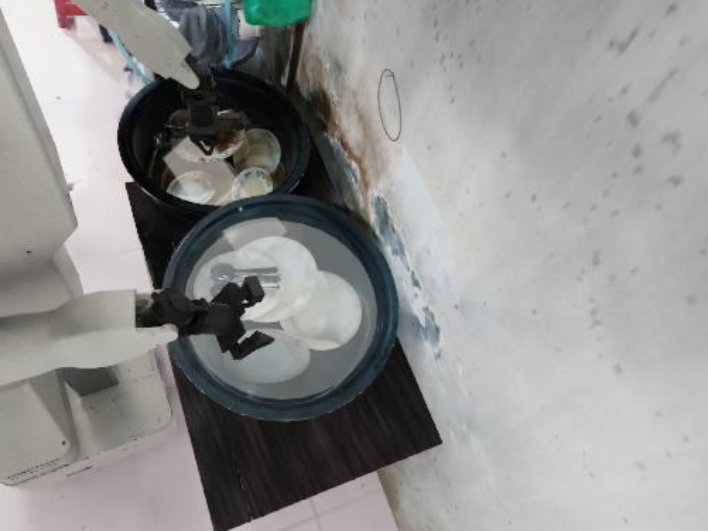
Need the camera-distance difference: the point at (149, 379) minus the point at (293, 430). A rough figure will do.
Approx. 0.4 m
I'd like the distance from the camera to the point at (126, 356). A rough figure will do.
Approx. 0.9 m
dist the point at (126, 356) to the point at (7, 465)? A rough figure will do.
Approx. 0.9 m
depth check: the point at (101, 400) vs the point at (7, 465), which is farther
The point at (101, 400)
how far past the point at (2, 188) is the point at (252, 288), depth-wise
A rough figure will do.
Approx. 0.2 m
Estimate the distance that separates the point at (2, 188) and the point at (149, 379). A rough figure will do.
Approx. 1.1 m
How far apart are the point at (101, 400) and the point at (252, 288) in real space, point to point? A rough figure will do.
Approx. 1.1 m
